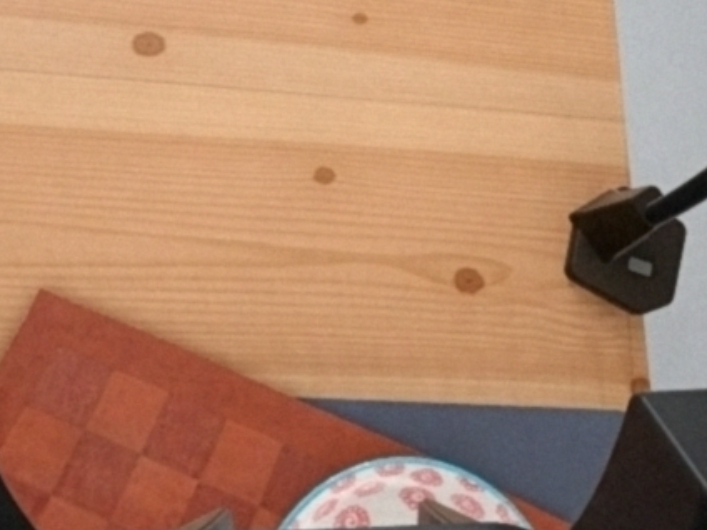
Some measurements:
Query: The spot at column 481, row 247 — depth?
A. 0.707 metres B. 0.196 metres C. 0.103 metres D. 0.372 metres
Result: D.
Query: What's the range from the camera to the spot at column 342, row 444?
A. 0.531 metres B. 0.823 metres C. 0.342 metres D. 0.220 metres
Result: C.
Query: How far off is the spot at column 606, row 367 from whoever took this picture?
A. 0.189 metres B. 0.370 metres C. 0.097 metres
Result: B.
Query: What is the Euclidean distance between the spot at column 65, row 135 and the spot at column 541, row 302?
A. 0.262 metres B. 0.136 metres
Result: A.
